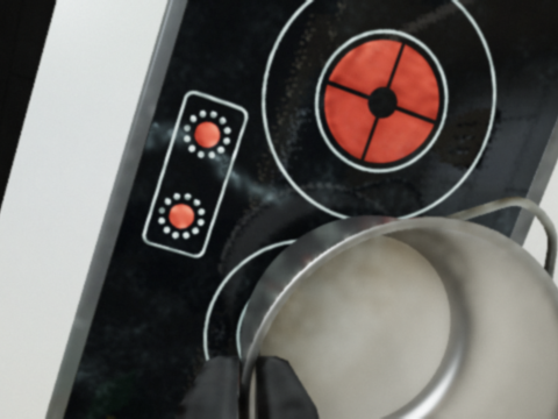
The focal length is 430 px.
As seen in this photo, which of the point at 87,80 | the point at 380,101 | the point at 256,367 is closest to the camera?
the point at 256,367

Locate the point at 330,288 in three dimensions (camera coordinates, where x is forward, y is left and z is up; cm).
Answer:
(19.2, -2.3, -3.5)

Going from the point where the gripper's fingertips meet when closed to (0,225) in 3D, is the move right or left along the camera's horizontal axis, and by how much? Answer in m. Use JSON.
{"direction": "left", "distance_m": 0.107}

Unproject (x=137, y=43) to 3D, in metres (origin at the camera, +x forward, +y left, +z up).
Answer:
(0.174, 0.059, 0.069)

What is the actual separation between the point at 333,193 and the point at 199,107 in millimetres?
70

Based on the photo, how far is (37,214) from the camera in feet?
0.576

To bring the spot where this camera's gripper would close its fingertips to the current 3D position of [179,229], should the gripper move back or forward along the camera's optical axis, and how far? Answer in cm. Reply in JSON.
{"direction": "forward", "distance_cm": 3.1}

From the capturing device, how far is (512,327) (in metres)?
0.182

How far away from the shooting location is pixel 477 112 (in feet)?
0.669

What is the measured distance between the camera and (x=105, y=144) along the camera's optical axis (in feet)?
0.581

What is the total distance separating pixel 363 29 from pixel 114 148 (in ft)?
0.390

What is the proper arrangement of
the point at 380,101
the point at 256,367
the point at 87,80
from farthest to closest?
the point at 380,101 > the point at 87,80 > the point at 256,367

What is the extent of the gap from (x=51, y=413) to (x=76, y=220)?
0.291ft

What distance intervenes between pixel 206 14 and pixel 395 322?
0.522ft

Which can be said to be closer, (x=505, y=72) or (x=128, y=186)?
(x=128, y=186)

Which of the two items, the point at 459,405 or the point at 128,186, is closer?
the point at 128,186

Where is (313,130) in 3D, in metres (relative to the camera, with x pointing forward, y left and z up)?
(0.190, -0.015, 0.035)

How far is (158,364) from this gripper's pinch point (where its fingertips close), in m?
0.059

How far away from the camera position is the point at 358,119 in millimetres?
193

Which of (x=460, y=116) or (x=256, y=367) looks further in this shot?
(x=460, y=116)

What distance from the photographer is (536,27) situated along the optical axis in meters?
0.203

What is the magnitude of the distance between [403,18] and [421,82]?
28mm

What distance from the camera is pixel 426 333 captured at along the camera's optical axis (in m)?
0.206

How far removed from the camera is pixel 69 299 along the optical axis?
0.602 ft

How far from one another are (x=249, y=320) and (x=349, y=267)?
54mm

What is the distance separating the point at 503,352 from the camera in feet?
0.616

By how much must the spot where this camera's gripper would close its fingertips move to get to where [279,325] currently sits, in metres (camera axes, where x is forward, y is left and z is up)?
(0.036, -0.012, 0.010)
